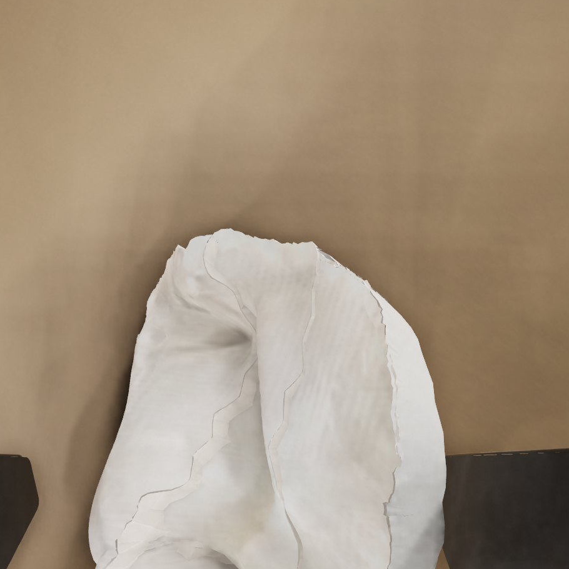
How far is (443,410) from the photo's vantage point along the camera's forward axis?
0.12 meters

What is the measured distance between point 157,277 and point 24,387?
0.04 metres

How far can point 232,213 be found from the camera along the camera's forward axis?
0.384ft

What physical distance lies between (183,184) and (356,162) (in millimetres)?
38

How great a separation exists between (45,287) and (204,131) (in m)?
0.05

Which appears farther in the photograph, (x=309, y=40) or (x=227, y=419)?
(x=309, y=40)

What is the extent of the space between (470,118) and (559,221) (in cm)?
3.0

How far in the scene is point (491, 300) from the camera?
0.388 ft

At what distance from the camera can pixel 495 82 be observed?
0.12 metres

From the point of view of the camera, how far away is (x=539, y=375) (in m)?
0.12

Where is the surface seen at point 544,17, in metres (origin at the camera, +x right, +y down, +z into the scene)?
(0.059, -0.060, 0.123)

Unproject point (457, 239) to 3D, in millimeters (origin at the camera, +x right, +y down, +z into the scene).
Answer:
(38, -10, 119)

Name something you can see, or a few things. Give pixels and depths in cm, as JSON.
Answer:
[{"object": "white crumpled tissue", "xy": [266, 451], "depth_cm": 8.4}]

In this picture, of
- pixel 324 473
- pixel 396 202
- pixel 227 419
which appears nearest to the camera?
pixel 324 473

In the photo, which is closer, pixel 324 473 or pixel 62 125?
pixel 324 473

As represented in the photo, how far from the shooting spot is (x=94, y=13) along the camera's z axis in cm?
11.9

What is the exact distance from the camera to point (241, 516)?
94mm

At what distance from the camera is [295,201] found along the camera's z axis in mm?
118
